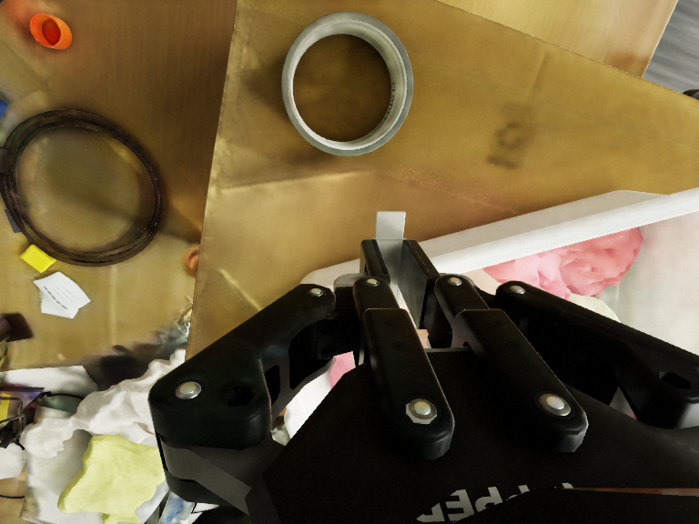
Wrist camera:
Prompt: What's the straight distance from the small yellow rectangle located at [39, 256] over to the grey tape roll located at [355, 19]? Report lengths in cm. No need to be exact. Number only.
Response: 59

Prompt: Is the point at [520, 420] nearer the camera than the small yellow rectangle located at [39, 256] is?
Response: Yes

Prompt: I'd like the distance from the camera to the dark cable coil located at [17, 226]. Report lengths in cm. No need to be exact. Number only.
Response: 57

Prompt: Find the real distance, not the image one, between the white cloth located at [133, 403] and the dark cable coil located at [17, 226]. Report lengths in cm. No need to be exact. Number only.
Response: 32

